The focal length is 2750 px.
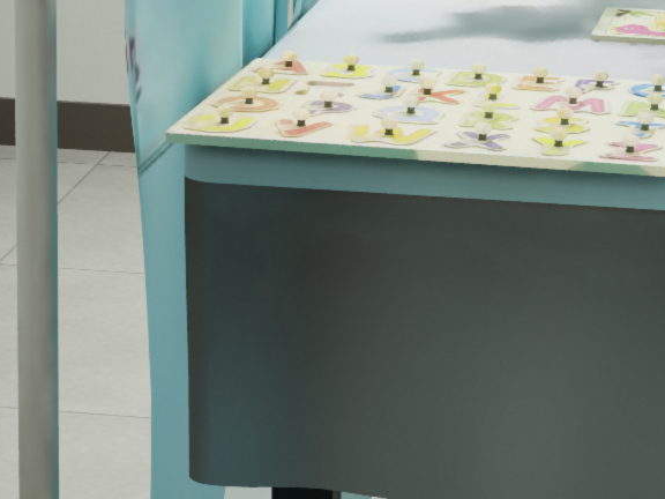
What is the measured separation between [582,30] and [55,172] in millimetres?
521

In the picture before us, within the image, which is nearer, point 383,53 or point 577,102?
point 577,102

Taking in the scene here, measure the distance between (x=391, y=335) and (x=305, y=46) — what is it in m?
0.316

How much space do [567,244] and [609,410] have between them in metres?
0.103

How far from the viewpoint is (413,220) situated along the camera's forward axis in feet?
5.178

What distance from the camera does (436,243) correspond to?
1.580 meters

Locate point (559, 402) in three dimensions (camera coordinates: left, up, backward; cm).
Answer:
(-13.1, -8.9, -159.5)

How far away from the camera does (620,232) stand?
156.2cm

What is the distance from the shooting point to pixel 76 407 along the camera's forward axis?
337.2cm

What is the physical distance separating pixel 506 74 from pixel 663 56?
15.0cm

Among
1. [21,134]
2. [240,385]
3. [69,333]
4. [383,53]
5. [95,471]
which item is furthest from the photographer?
[69,333]

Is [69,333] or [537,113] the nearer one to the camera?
[537,113]

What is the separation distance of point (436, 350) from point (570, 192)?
124 mm

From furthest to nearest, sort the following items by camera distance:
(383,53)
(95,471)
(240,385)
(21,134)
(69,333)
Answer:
(69,333)
(95,471)
(383,53)
(240,385)
(21,134)

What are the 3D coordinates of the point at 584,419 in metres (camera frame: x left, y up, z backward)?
(-0.146, -0.099, -1.595)

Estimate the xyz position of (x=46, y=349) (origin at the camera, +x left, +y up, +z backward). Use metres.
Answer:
(0.161, -0.056, -1.556)

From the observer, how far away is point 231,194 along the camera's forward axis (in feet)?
5.220

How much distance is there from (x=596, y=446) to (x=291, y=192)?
0.756 ft

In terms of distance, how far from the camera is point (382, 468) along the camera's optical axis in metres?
1.623

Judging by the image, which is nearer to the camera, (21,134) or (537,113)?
(21,134)

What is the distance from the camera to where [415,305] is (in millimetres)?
1592

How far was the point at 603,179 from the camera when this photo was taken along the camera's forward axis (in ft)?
5.101

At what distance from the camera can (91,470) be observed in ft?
10.373
